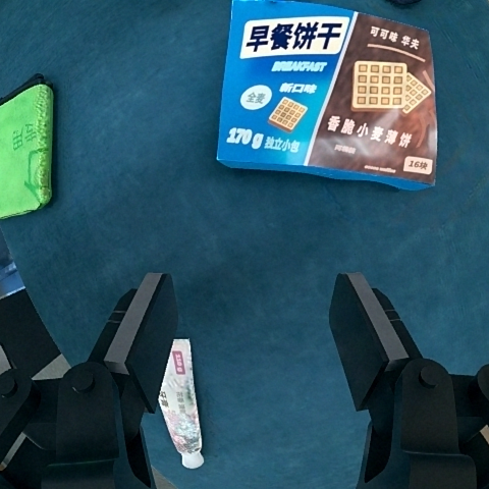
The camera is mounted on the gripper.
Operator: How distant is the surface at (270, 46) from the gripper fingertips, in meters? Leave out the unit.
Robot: 0.180
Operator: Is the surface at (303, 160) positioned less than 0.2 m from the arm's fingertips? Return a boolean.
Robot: True
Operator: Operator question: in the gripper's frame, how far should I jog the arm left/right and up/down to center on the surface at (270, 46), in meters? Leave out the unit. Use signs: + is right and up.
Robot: (0.015, 0.102)
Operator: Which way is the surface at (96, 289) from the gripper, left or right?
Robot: left
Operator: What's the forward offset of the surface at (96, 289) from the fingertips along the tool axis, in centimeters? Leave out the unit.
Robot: 14.9
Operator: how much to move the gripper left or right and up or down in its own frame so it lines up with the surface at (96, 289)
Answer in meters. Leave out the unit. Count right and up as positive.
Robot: (-0.163, -0.114)
